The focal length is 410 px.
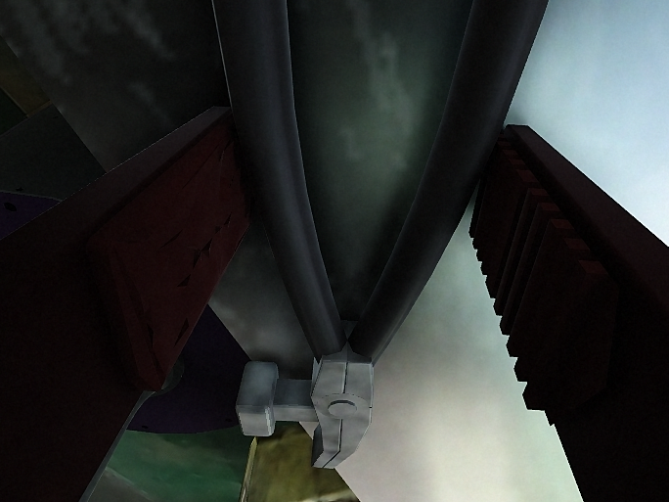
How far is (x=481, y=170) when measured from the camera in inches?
2.59

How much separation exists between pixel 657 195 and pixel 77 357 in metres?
0.096

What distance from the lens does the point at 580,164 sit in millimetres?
74

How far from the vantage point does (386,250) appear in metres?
0.093

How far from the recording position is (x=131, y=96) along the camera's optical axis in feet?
0.247

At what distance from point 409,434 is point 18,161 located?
20.55 inches

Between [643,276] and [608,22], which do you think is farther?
[608,22]

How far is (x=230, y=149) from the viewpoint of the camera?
6.6 centimetres

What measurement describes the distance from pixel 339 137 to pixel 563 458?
0.157 meters

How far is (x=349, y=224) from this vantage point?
0.090m

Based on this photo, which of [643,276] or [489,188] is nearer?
[643,276]

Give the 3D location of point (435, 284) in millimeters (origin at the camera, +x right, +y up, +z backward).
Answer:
(25, -8, -99)

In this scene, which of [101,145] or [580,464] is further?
[101,145]

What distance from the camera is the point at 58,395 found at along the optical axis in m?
0.036

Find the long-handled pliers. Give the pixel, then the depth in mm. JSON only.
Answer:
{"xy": [259, 36], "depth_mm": 54}

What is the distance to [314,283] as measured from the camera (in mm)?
86

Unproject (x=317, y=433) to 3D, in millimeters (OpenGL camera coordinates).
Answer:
(-5, -65, -148)

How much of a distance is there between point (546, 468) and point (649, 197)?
13.4 centimetres
